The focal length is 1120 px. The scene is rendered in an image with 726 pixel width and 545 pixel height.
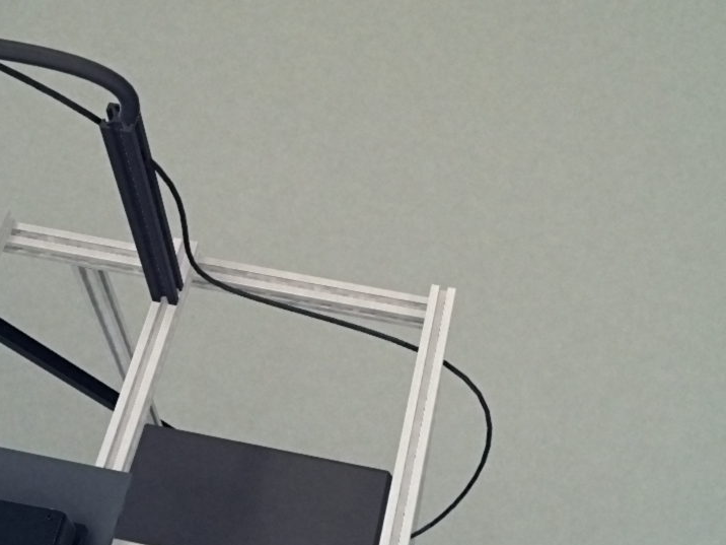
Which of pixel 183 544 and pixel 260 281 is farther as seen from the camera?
pixel 183 544

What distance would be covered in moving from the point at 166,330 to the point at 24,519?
0.19 meters

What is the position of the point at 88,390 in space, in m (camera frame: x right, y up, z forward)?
(-0.363, -0.156, 1.482)

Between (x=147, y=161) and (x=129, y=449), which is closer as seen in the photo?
(x=147, y=161)

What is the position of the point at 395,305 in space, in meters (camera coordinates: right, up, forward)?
(0.026, -0.027, 0.892)

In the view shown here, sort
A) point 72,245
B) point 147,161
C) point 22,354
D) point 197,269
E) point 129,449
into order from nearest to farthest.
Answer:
point 147,161, point 129,449, point 197,269, point 72,245, point 22,354

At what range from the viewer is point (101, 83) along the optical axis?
65.7 centimetres

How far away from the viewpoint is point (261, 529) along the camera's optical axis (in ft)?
3.39

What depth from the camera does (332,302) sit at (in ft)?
2.94

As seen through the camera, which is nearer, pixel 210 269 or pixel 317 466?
pixel 210 269

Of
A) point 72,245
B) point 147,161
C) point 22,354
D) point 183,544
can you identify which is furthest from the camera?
point 22,354

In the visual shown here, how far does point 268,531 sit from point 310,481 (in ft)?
0.20

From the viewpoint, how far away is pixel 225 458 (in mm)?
1070

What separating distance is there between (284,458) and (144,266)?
12.55 inches

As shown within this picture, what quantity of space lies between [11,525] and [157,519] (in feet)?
1.07

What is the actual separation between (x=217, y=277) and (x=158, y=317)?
62mm

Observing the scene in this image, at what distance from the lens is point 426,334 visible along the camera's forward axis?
2.809 ft

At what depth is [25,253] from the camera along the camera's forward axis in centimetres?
93.0

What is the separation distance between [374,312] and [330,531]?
0.25 meters

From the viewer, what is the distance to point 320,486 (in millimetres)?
1056

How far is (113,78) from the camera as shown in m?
0.66

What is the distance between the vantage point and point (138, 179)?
72.5 cm

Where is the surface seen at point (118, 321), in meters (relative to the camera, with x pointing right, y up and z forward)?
(-0.227, -0.045, 1.039)
